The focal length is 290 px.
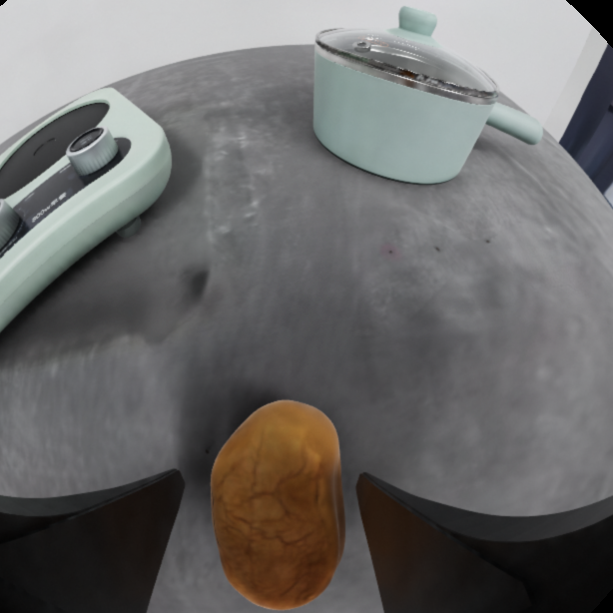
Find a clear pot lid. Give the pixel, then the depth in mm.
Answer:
(405, 41), 141 mm

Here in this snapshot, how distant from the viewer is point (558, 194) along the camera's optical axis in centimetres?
25.2

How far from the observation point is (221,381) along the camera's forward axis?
14.5 cm

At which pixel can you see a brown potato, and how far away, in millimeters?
(293,533), 75 millimeters

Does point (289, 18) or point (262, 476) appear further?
point (289, 18)

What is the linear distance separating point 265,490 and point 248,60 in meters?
0.55

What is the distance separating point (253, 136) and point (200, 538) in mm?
308

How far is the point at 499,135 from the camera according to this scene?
0.29 metres

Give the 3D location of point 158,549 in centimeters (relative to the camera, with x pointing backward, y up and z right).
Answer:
(-6.6, -8.4, -5.0)

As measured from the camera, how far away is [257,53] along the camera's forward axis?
1.237 feet

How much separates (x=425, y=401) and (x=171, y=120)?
360mm

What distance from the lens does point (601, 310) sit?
182 millimetres

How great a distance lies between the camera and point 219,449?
0.13 m

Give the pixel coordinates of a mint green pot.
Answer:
(418, 127)

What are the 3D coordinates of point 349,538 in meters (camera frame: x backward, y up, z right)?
(-0.112, -0.115, 0.024)

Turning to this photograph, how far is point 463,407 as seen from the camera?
0.14 meters

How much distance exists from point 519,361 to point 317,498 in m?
0.16

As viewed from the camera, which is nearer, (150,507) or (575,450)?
(150,507)

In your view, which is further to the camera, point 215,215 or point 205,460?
point 215,215

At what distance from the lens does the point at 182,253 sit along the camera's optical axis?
0.18 m
